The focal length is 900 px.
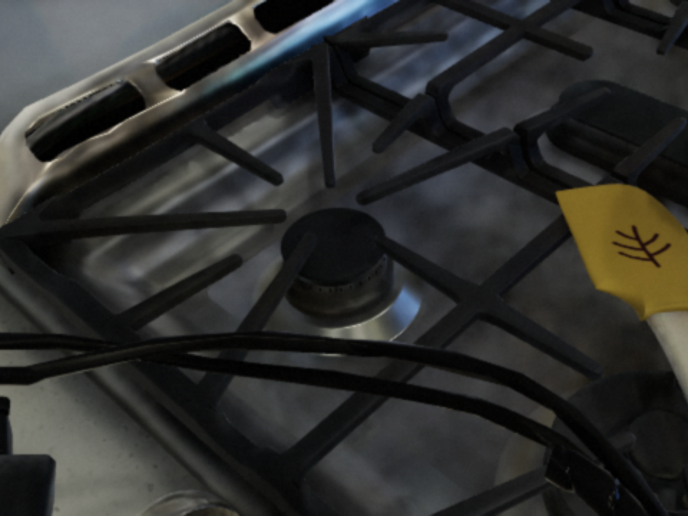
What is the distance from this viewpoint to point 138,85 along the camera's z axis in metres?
0.611

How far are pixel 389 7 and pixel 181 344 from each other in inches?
20.08

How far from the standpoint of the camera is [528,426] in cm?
22.2

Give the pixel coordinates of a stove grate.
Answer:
(366, 32)

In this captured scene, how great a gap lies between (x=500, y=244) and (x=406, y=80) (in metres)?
0.185

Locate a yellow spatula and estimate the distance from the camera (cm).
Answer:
(615, 247), 47.7 cm

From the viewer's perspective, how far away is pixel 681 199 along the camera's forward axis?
59.7 centimetres

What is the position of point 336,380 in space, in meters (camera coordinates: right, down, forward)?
(-0.002, 0.034, 0.246)

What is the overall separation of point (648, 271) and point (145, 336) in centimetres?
27.6

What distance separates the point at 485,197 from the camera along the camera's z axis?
645mm

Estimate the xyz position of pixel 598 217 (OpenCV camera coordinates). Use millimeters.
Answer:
(143, -23, 499)

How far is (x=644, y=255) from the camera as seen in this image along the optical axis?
1.539 feet

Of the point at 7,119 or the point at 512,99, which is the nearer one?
the point at 7,119

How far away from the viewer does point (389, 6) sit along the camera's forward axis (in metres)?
0.697

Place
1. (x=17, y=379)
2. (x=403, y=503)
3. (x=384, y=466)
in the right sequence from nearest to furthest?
1. (x=17, y=379)
2. (x=403, y=503)
3. (x=384, y=466)

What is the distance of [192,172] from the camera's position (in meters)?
0.626

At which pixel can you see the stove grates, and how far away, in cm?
(314, 65), 64.3 cm

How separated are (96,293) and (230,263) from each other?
92mm

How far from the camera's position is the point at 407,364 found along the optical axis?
0.439 meters

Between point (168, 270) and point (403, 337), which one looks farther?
point (168, 270)
